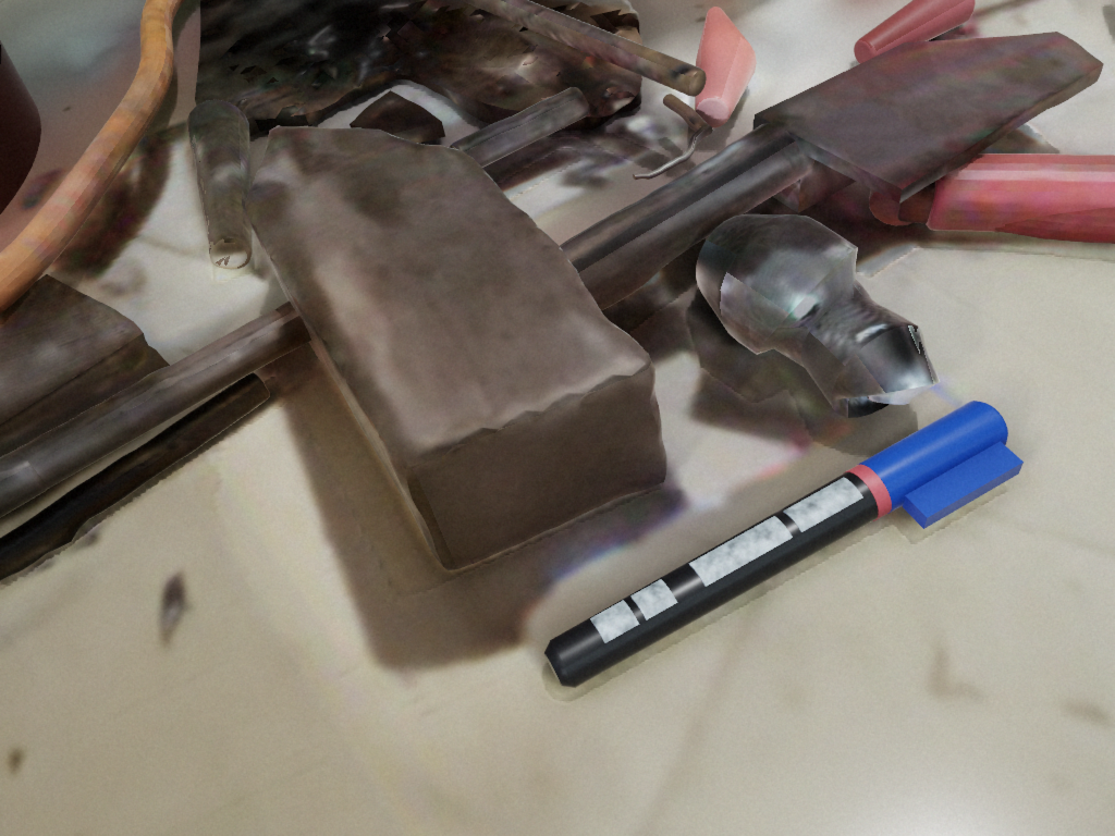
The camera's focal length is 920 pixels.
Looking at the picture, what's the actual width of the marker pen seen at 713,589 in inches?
0.6
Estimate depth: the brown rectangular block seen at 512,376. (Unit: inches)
10.0
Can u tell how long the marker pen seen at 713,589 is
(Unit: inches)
4.2
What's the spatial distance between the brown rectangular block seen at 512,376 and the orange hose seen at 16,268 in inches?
8.8
